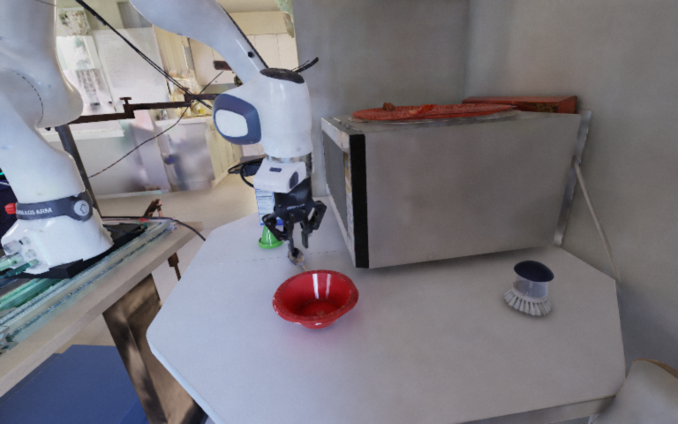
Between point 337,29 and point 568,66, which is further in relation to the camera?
point 337,29

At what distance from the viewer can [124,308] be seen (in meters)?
0.692

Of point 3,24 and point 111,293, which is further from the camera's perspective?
point 111,293

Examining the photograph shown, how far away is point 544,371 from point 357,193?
38.8 cm

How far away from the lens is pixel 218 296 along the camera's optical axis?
61.2 cm

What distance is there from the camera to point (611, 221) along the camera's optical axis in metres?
0.586

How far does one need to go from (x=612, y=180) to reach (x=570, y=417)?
1.456 ft

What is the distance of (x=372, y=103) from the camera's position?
1074mm

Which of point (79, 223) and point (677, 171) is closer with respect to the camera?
point (677, 171)

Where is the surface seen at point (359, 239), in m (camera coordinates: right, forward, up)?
(0.042, 0.603, -0.056)

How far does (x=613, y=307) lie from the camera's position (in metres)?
0.517

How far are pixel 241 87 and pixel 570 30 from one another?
27.20 inches

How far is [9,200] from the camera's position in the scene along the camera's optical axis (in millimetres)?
783

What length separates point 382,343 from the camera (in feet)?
1.553

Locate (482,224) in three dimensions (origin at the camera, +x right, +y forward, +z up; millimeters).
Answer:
(303, 630, -27)

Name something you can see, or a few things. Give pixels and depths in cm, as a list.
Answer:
- round place mat [491,116]: 58.1 cm
- cord [576,163]: 62.9 cm
- dish scrub brush [530,291]: 50.4 cm
- round red disc [364,116]: 72.4 cm
- red bowl [317,299]: 58.0 cm
- microwave [490,186]: 60.0 cm

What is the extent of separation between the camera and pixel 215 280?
2.189 feet

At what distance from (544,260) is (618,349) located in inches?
9.98
